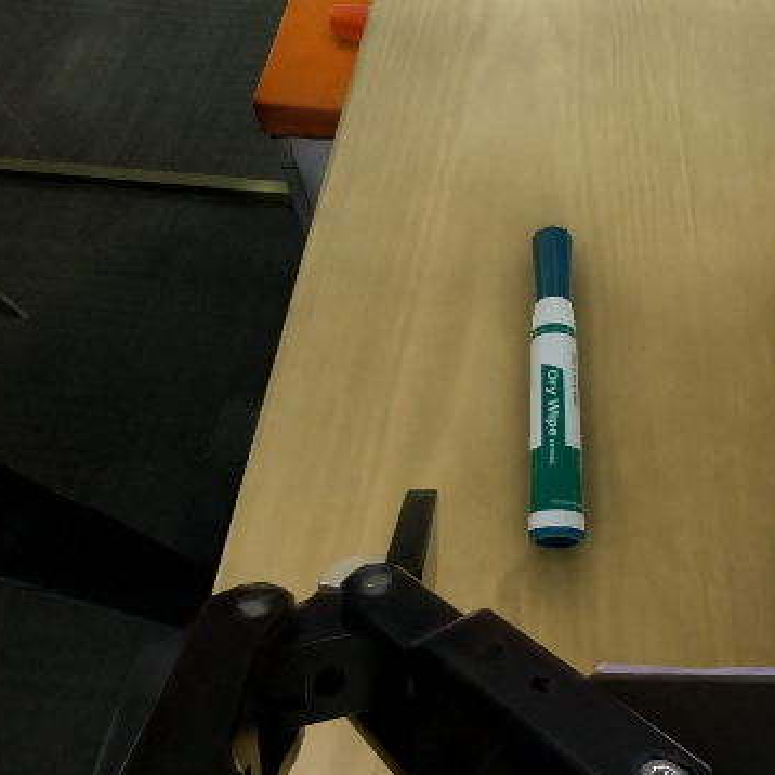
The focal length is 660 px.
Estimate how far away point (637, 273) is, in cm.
28.8
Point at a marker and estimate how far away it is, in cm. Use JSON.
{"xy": [559, 503], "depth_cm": 22.2}
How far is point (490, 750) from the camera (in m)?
0.098
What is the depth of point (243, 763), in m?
0.081
